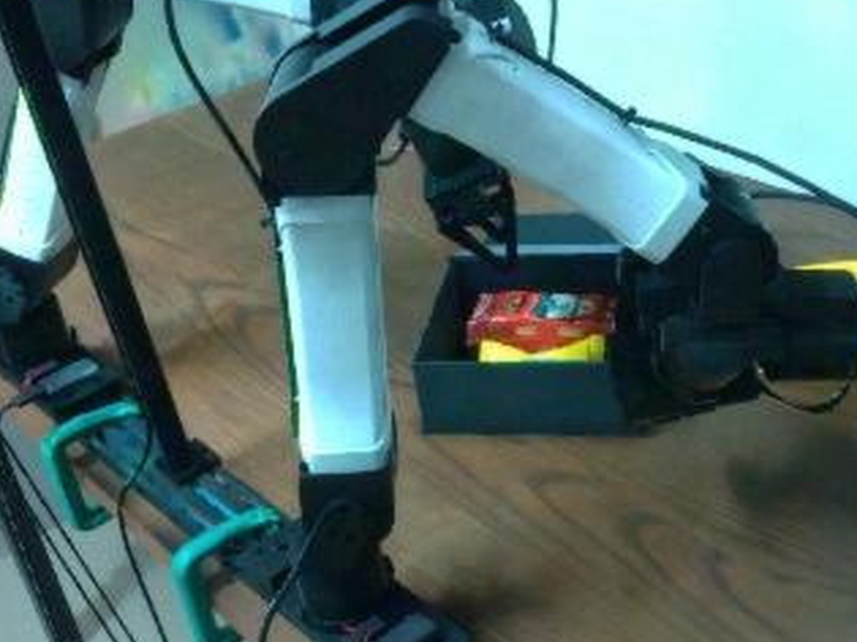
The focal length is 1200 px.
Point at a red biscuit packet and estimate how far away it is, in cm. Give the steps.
Pixel: (561, 327)
Edge pixels: (468, 326), (625, 314)
Size in pixels = √((625 - 468)² + (326 - 314)²) = 157 px
Real size ≈ 15.0 cm
Depth = focal length × real size / size in pixels = 1200 × 15.0 / 157 = 114.6 cm
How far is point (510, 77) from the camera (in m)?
0.65
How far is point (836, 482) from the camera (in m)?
0.98
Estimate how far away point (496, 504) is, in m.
0.99
